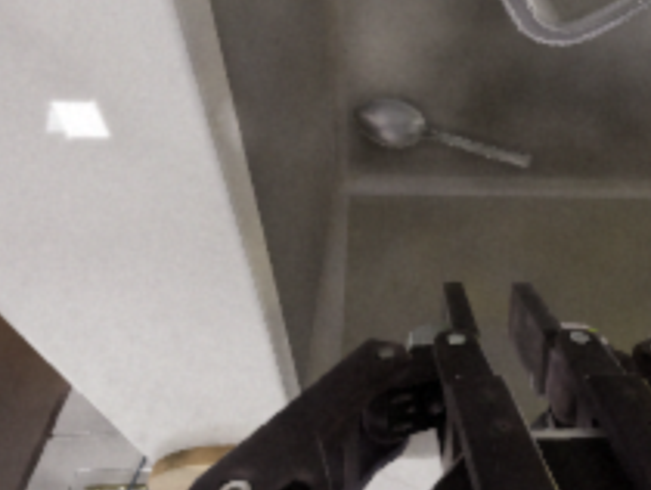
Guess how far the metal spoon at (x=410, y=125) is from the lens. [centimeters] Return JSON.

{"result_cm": 35.7}

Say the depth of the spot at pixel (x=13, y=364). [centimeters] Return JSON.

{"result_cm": 112.1}

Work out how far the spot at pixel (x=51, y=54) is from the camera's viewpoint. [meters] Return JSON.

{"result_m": 0.098}

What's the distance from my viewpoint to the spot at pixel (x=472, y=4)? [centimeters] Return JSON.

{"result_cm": 29.5}

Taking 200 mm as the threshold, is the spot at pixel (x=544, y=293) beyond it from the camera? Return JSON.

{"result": true}

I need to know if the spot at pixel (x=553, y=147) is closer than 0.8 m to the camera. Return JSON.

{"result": true}

